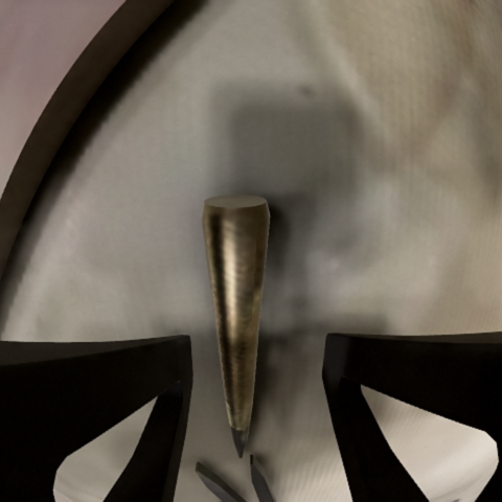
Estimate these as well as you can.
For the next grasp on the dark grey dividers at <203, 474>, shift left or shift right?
Easy: left.
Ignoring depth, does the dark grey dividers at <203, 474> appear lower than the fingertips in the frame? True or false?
True.
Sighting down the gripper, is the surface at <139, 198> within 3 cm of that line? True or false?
False.
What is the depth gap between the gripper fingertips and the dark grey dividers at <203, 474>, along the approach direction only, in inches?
Around 1.3 in forward.
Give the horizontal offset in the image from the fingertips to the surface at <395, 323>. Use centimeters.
Looks like 5.4 cm to the right.
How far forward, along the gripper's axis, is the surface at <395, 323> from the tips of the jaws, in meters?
0.022 m more.
